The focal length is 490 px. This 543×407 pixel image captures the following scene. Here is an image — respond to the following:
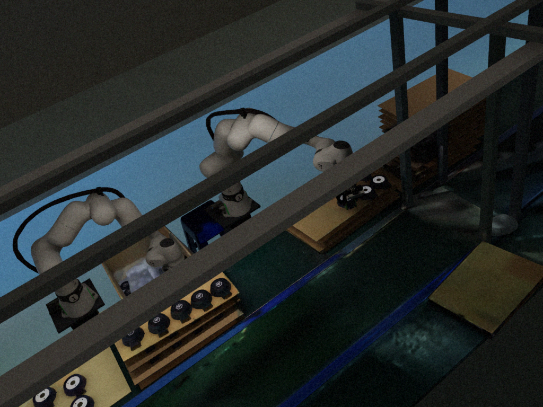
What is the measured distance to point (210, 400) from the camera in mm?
1881

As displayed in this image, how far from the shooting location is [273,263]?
2375 mm

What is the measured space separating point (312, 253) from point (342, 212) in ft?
0.81

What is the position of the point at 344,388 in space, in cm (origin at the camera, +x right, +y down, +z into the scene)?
(26.8, 67.4, 180.0)

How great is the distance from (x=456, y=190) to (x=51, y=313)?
2.08 metres

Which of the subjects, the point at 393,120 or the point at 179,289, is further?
the point at 393,120

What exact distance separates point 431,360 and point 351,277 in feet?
1.68

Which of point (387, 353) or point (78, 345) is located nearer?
point (78, 345)

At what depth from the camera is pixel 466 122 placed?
8.417 feet

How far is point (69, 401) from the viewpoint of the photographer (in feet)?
6.60

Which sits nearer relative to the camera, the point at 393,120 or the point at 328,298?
the point at 328,298

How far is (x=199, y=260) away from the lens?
3.490 ft

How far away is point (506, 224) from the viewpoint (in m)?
2.16

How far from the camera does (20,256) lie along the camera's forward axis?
7.296 feet

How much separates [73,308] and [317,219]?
4.069 feet

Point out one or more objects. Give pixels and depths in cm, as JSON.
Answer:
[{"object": "green conveyor belt", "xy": [427, 249], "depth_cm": 222.8}]

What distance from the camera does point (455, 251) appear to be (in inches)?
85.79

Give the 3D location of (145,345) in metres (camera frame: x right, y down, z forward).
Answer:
(-0.514, 0.577, 2.008)
